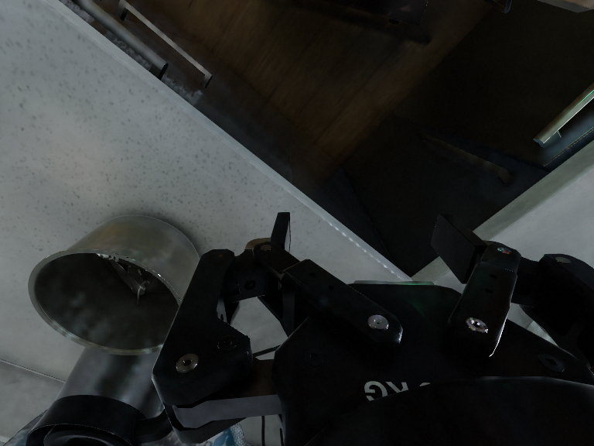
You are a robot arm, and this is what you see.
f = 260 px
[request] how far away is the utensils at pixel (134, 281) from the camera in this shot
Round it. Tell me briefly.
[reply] Around 40 cm.
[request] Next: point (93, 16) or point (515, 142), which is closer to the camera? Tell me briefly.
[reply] Point (93, 16) is closest.
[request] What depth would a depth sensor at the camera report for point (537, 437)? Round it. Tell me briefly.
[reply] Looks like 3 cm.
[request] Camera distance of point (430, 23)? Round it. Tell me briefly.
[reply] Around 101 cm.
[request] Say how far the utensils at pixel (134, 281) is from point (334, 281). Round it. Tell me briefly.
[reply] Around 42 cm, point to point.
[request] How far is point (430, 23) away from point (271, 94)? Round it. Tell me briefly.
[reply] Straight line: 67 cm.
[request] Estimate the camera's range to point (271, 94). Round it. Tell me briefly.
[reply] About 112 cm from the camera.
